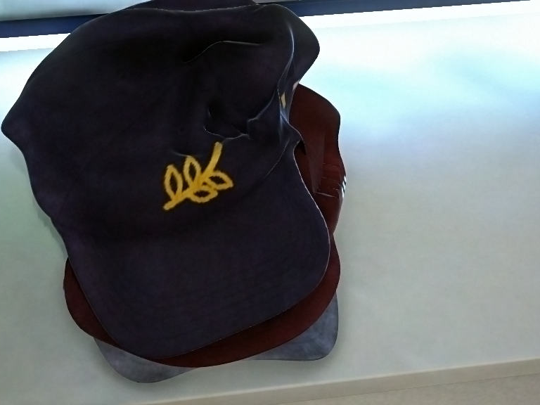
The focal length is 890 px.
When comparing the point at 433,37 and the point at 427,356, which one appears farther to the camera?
the point at 433,37

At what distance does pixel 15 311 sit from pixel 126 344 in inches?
5.01

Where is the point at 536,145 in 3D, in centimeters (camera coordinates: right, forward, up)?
(22.1, 72.5, 4.7)

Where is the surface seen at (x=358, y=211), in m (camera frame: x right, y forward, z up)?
(0.067, 0.673, -0.007)

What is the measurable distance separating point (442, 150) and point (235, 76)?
0.756ft

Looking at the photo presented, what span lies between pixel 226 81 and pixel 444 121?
25.9 centimetres

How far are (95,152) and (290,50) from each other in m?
0.144

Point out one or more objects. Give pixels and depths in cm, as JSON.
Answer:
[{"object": "dark blue cap", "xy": [183, 155], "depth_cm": 53.9}]

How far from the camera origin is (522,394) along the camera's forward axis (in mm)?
609

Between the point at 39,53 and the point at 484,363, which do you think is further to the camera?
the point at 39,53

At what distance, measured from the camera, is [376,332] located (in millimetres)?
581

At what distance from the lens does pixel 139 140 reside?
0.541m

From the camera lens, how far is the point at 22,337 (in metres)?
0.591

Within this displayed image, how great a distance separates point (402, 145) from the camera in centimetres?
73.2

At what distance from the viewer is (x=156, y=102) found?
1.818ft

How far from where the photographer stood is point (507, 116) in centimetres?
75.7

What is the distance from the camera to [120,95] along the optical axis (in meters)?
0.556

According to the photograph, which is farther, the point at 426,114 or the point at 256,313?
the point at 426,114
